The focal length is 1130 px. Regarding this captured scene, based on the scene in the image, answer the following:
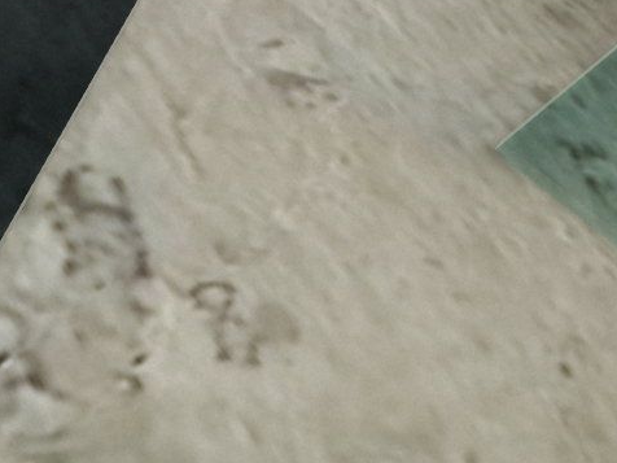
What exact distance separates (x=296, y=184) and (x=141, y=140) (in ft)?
0.128

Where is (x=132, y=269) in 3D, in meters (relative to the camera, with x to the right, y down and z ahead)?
(-0.038, 0.008, 0.240)

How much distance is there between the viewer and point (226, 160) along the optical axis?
0.271m

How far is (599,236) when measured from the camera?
0.302 meters

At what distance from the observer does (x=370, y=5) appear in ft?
1.095

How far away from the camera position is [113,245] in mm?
242

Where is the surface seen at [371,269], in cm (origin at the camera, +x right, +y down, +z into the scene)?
(1.4, 0.8, 26.6)

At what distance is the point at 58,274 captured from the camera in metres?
0.232

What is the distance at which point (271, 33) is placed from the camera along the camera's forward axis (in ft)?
1.014

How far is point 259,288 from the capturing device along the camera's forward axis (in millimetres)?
250

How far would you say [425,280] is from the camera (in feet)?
0.885

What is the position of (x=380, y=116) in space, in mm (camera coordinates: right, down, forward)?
(19, -31, 303)

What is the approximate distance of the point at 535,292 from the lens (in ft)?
0.920
